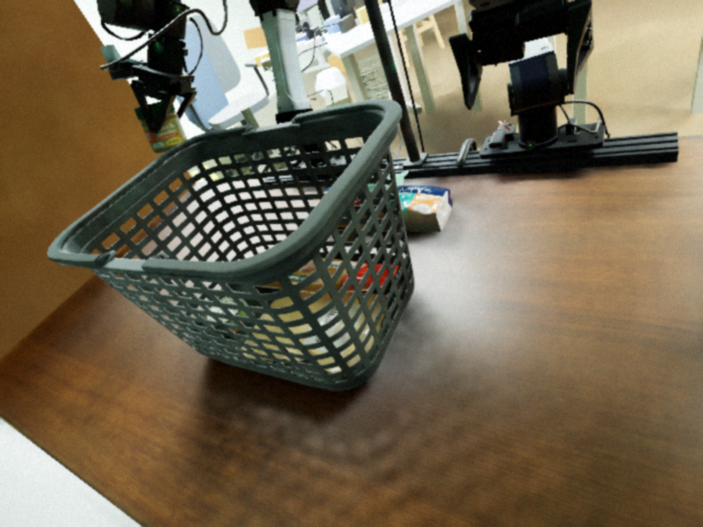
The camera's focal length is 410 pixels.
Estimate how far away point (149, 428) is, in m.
0.617
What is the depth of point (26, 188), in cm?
97.2
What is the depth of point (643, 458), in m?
0.369
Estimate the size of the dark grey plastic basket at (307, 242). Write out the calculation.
Real span ≈ 39.4 cm
Edges: (72, 266), (407, 241)
Span in pixels = √((407 - 72)² + (266 - 241)²) = 336 px
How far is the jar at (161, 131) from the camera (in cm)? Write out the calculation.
Real span ≈ 6.6 cm
Edges: (147, 138), (181, 123)
Span in pixels = √((181 - 147)² + (138 - 123)²) = 37 px
Depth = focal length · real span / span in pixels = 410 · 6.6 / 37 = 73.1 cm
